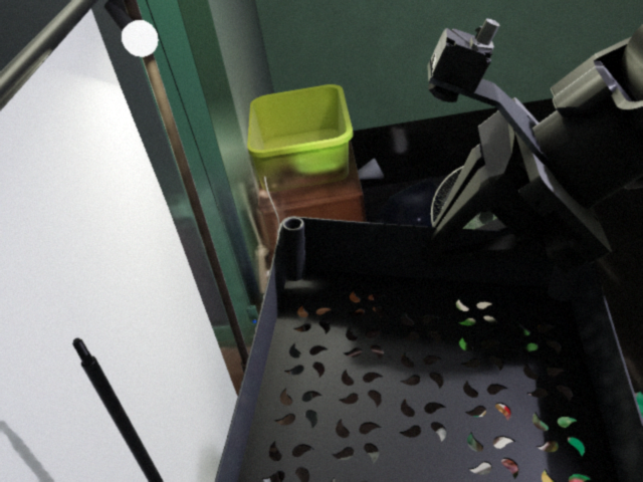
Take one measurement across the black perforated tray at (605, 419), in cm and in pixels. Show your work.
Actual size: about 19.8 cm
Opposite edges: (250, 348), (620, 348)
Size in pixels = 620 - 250 = 370 px
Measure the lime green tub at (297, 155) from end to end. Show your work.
Actual size: about 36.1 cm
Opposite edges: (247, 147), (352, 129)
Size in pixels = sqrt((352 - 247)^2 + (147 - 129)^2) = 107 px
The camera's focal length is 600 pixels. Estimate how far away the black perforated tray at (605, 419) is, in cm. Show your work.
Distance = focal length * actual size / size in pixels = 600 * 19.8 / 370 = 32.1 cm
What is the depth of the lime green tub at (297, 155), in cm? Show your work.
Distance = focal length * actual size / size in pixels = 600 * 36.1 / 107 = 202.4 cm
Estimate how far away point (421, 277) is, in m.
0.410
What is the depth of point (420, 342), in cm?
36.5
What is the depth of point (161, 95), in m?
1.018
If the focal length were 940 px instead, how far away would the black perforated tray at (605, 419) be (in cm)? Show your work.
Distance = focal length * actual size / size in pixels = 940 * 19.8 / 370 = 50.3 cm
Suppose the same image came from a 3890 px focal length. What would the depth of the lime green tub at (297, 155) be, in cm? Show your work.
Distance = focal length * actual size / size in pixels = 3890 * 36.1 / 107 = 1312.4 cm
